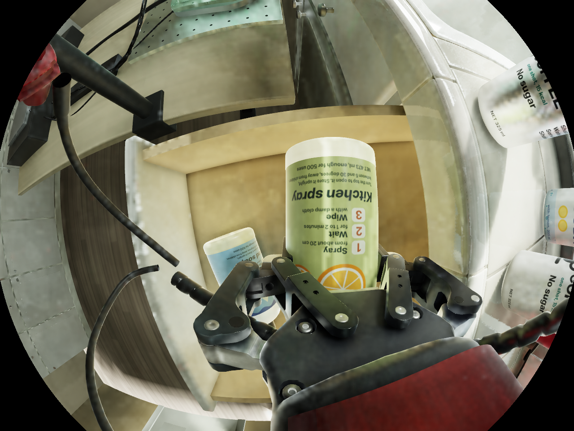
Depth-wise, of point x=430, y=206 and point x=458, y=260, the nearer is point x=458, y=260.
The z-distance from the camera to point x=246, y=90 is 0.28 m.
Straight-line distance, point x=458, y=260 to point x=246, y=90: 0.35 m.
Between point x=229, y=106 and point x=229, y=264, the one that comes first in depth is point x=229, y=264.
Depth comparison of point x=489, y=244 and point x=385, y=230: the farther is point x=385, y=230.
